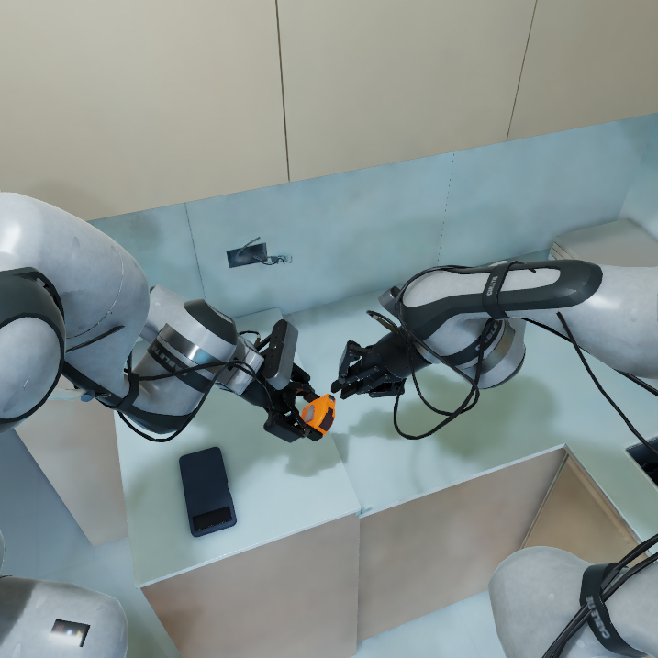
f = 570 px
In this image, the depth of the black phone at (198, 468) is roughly 1.074 m.
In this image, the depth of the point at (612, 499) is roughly 1.054 m.
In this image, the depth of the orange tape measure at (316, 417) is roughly 0.952 m.
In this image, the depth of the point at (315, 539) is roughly 1.047 m.
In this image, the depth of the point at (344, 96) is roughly 0.770 m.
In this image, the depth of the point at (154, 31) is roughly 0.644 m.
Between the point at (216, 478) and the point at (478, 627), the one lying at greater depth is the point at (478, 627).
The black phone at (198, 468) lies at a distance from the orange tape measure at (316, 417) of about 0.279 m.
